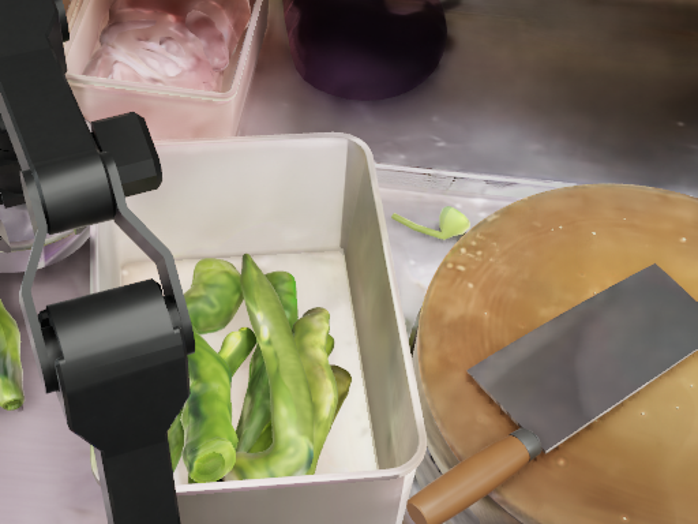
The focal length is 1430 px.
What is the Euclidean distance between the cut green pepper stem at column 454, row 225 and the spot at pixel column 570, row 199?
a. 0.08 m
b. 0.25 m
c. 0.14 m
c
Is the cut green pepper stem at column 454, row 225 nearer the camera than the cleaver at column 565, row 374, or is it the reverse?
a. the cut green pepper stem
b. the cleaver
b
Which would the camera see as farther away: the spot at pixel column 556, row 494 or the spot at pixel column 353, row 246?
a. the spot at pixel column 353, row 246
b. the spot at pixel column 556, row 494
a
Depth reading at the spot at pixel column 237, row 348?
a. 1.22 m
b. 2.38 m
a
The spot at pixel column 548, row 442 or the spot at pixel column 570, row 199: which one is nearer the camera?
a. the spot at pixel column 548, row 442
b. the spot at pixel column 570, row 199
a
